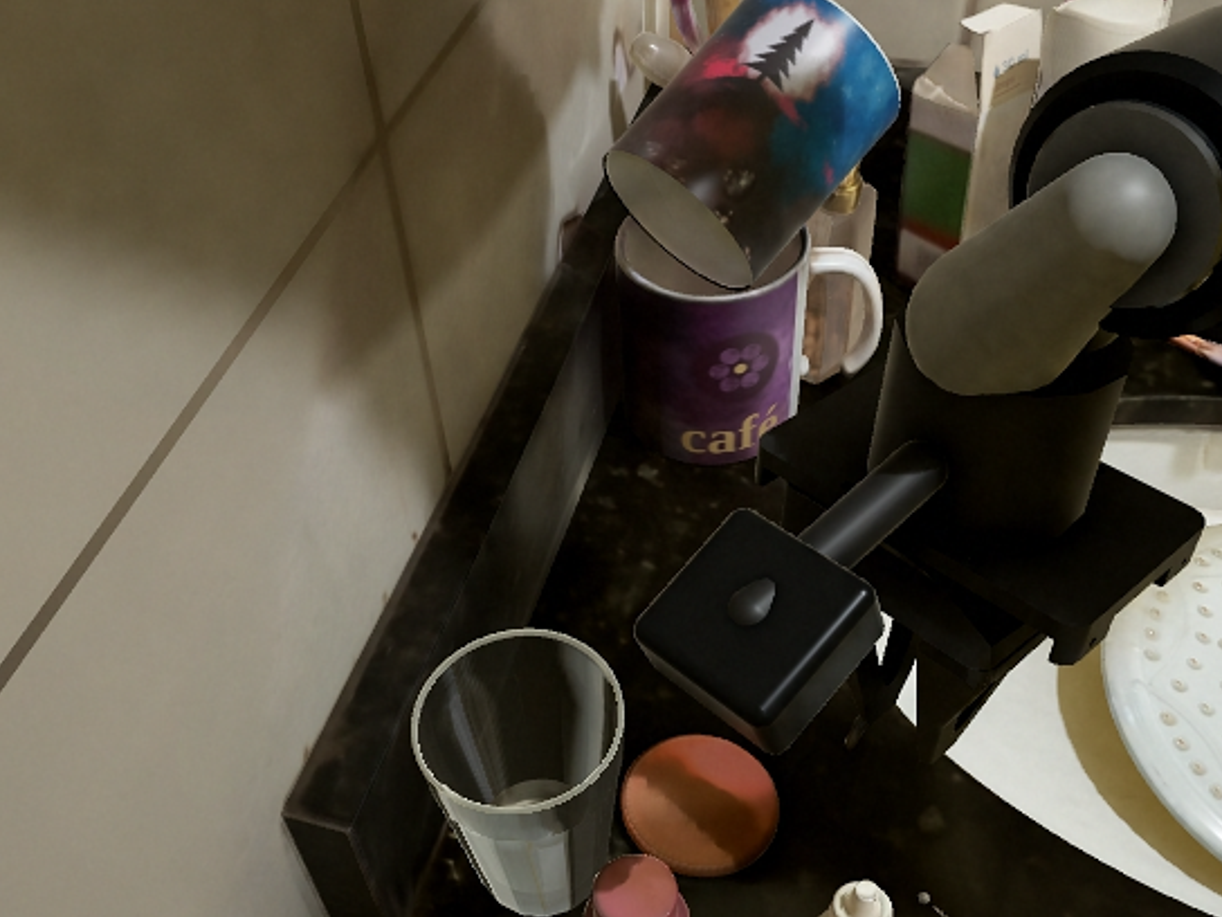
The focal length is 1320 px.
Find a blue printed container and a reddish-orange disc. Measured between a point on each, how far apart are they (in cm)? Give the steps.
Blue printed container: pixel (778, 160), depth ~ 50.2 cm
Reddish-orange disc: pixel (670, 819), depth ~ 47.3 cm
Offset across the image ~ 24.8 cm
Depth offset = 50.2 - 47.3 = 2.9 cm
Total distance = sqrt(offset across the image**2 + depth offset**2) = sqrt(24.8**2 + 2.9**2) = 25.0 cm
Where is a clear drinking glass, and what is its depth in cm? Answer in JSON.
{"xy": [531, 810], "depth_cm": 38.7}
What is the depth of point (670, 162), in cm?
49.8
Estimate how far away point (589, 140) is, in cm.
58.8
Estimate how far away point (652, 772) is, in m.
0.49
